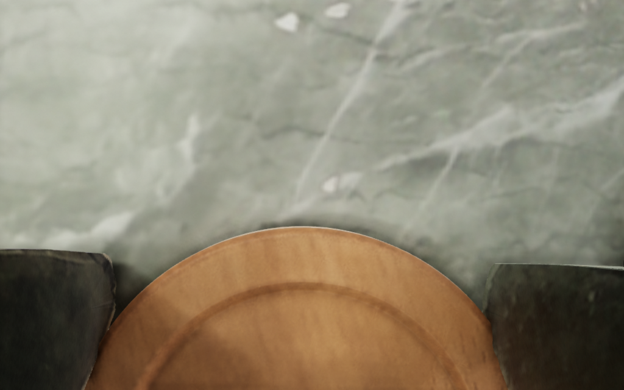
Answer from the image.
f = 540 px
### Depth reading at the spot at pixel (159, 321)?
4.0 inches

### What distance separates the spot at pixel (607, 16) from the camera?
4.6 inches

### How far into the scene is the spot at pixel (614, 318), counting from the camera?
2.6 inches

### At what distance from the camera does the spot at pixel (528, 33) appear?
4.6 inches

